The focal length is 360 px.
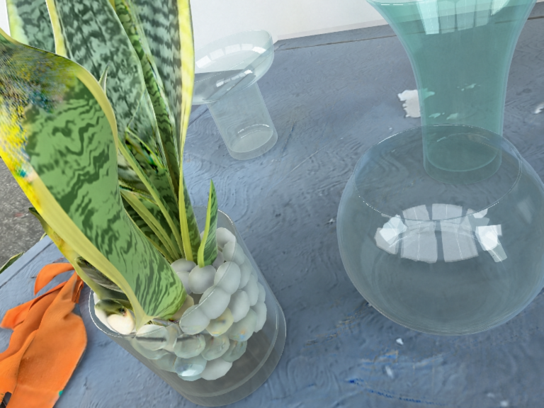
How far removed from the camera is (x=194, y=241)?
0.311 metres

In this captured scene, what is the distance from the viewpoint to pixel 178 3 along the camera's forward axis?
242 millimetres

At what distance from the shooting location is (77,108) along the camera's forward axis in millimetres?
165

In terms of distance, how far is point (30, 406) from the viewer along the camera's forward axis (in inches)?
15.59

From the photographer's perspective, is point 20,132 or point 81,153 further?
point 81,153

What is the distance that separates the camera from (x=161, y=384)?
37.0cm

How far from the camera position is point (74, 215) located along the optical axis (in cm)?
16.0

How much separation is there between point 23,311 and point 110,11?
1.499ft

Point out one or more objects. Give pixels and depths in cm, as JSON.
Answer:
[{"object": "clear glass vase", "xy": [248, 335], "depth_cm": 29.8}, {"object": "empty glass vase", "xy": [249, 137], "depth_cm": 61.3}, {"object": "round glass bowl", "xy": [452, 233], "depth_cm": 22.5}]

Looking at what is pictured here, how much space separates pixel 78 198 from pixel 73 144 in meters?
0.025

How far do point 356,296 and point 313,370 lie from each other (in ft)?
0.282

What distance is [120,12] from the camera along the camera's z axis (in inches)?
10.51

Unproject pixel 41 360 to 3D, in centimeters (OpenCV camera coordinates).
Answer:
(-27.5, 18.7, 42.8)

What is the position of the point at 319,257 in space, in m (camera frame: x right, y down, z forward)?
(0.056, 0.063, 0.423)

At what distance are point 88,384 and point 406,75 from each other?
696 millimetres

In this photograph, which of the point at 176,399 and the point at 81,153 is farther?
the point at 176,399

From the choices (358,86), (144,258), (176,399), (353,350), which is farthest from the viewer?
(358,86)

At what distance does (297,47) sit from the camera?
1.007m
